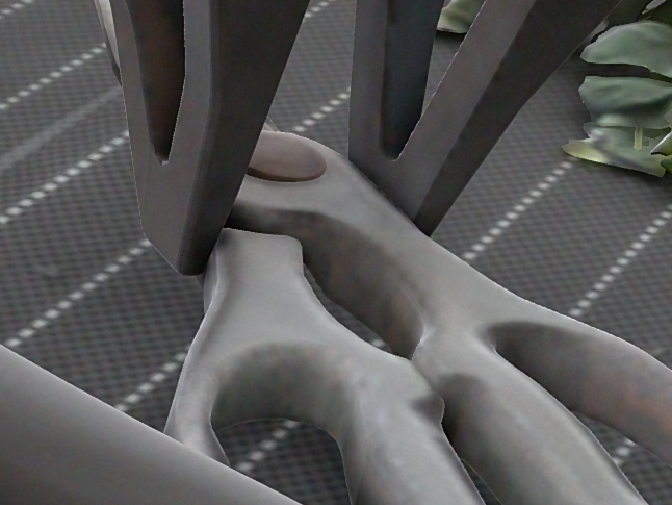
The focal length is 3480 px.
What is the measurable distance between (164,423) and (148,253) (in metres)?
0.055

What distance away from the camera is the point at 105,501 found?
0.960ft

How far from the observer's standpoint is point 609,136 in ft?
1.946

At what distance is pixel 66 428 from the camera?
300mm

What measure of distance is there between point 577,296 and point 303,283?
79mm

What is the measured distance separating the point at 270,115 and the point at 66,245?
0.074 m

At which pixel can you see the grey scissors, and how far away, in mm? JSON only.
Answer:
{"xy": [472, 371], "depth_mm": 445}

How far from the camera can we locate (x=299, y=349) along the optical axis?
44.8cm

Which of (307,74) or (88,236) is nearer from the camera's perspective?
(88,236)

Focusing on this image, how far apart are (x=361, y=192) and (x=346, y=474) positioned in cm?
6.1

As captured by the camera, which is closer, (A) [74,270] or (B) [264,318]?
(B) [264,318]

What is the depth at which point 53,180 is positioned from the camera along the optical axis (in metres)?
0.533

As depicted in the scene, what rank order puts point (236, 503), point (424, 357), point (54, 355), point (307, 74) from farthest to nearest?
point (307, 74), point (54, 355), point (424, 357), point (236, 503)

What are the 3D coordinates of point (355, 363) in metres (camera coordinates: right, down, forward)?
(0.002, 0.014, 0.447)

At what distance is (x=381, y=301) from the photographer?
1.549 ft

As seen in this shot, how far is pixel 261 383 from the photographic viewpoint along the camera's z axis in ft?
1.467

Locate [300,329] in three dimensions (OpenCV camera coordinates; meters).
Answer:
(-0.005, 0.010, 0.452)

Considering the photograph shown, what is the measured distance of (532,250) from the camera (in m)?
0.545
